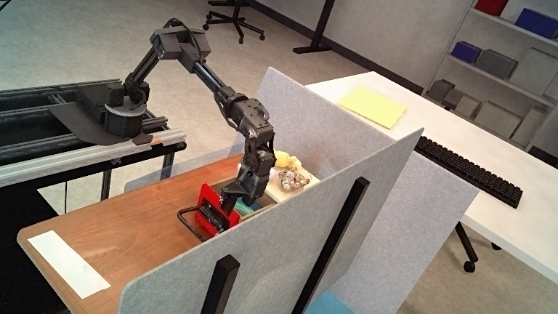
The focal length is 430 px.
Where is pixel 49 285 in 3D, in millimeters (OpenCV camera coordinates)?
(-593, 331, 1104)

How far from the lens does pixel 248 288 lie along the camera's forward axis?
0.58 metres

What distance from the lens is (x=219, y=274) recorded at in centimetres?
45.6

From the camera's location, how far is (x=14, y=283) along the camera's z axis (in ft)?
3.32

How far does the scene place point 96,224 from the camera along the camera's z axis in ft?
2.67

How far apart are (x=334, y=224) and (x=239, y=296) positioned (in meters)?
0.23

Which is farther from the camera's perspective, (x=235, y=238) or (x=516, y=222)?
(x=516, y=222)

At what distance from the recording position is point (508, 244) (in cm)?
109.5

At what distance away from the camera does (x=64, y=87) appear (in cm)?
112.9

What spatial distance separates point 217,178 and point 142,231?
0.26 metres

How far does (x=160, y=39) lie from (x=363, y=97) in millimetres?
1030

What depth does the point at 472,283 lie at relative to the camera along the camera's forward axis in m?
2.08

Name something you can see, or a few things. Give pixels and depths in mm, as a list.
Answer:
- leopard plush toy [294,176]: 927 mm

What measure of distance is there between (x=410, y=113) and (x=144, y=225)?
1.18 meters

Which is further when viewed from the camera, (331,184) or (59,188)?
(59,188)

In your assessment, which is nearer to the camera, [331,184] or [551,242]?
[331,184]

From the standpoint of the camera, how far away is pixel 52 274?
70.2 centimetres

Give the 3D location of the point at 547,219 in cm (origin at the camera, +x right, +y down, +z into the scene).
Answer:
(79.2, 18.3, 126.4)
